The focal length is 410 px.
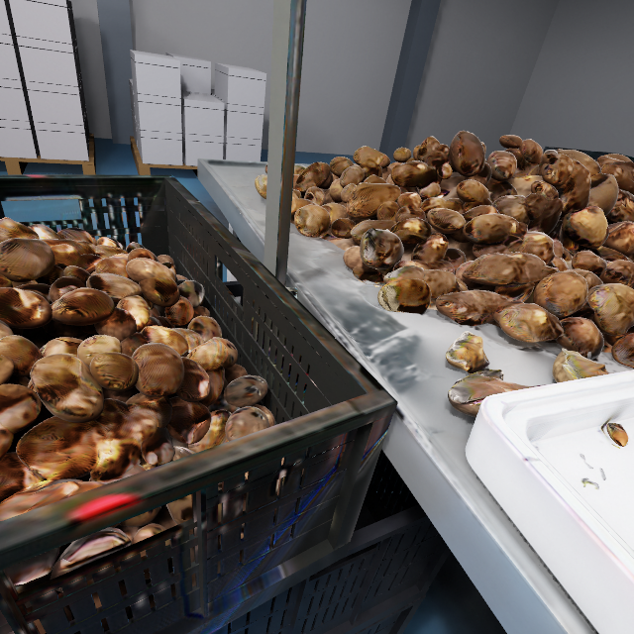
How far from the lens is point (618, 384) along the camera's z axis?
338 mm

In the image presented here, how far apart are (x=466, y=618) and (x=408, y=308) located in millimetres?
853

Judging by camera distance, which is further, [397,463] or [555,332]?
[555,332]

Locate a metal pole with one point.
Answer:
[278, 216]

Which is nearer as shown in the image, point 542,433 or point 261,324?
point 542,433

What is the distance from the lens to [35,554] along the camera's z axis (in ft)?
0.64

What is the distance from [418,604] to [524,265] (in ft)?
1.94

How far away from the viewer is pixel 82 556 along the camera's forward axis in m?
0.27

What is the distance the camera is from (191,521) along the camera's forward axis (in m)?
0.28

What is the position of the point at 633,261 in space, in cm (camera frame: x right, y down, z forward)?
(47.4, -8.4, 61.4)

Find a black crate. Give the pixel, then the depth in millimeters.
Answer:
[280, 346], 426 millimeters

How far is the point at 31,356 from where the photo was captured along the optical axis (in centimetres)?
35.5

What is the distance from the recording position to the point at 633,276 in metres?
0.50

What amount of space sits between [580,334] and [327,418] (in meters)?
0.32

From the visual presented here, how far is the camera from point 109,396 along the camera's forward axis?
36.7 cm

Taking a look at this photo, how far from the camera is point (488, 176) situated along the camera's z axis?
586mm

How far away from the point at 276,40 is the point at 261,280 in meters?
0.22

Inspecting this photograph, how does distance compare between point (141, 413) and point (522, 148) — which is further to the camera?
point (522, 148)

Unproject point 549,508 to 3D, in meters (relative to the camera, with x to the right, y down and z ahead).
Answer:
(0.134, 0.110, 0.235)
